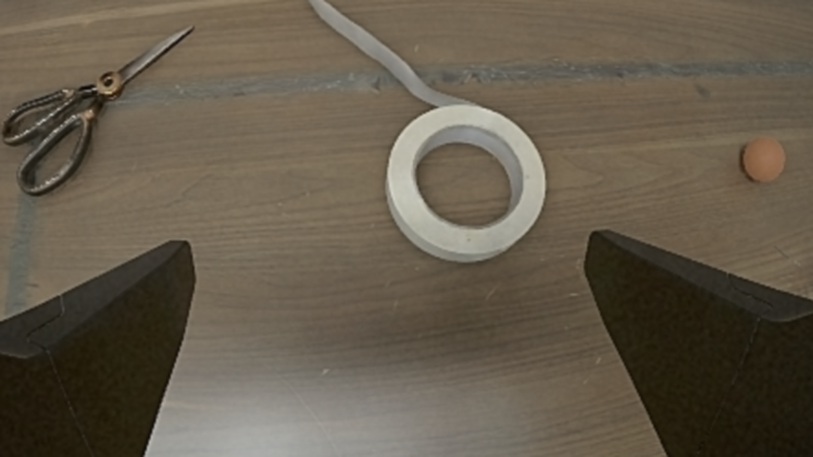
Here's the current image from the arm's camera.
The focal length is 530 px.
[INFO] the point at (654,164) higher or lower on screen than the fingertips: Higher.
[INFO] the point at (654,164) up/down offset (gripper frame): Down: 8 cm.
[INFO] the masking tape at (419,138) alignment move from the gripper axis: Right: 4 cm, down: 5 cm.
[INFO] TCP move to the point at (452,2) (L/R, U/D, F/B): Right: 9 cm, up: 4 cm, forward: 39 cm.
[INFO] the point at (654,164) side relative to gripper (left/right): Right.
